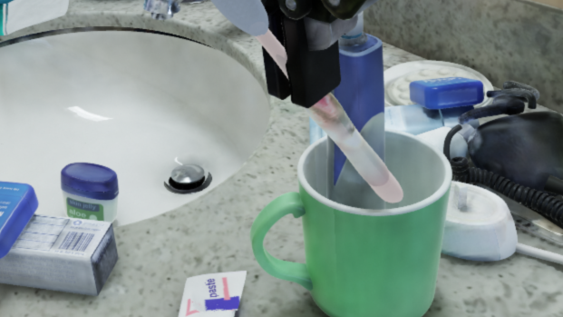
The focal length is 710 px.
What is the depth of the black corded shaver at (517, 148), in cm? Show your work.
True size: about 5.9 cm
Edges: (492, 172), (558, 113)
Apparent size = sqrt((558 - 492)^2 + (172 - 113)^2) = 89 px
Depth = focal length * true size / apparent size = 710 * 5.9 / 89 = 47.1 cm
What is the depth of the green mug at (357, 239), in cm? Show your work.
True size: about 10.5 cm
Edges: (314, 302), (426, 141)
Apparent size = sqrt((426 - 314)^2 + (302 - 141)^2) = 196 px
Depth = focal length * true size / apparent size = 710 * 10.5 / 196 = 38.0 cm
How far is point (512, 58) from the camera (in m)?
0.561
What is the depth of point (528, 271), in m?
0.406
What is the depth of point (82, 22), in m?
0.840
